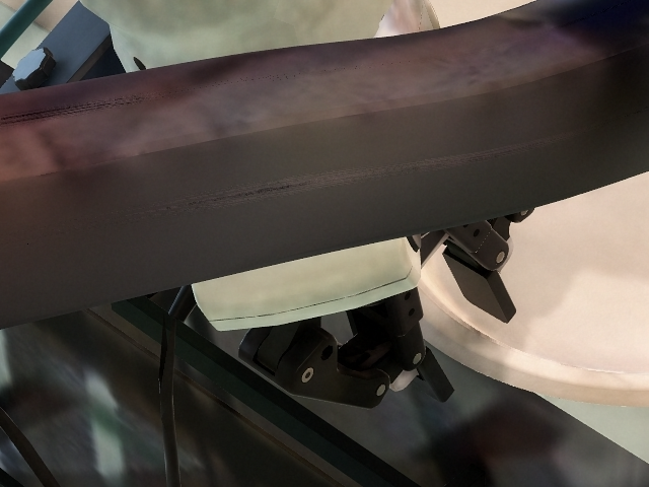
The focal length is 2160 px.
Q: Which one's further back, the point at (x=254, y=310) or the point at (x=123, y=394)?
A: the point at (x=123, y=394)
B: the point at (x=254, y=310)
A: A
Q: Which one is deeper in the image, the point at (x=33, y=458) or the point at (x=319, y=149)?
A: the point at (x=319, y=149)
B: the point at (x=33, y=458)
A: B
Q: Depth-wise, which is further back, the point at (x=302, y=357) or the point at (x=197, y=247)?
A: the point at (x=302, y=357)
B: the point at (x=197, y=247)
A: A
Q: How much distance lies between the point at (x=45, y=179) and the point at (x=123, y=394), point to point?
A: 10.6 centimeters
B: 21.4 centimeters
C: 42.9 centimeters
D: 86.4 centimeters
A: D
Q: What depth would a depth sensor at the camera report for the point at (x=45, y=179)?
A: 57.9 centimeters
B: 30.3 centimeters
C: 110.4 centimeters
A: B
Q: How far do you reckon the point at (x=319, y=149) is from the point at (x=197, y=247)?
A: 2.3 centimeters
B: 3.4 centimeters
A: A
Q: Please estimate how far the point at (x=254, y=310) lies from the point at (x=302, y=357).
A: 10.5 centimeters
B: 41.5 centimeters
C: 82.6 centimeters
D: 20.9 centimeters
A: A
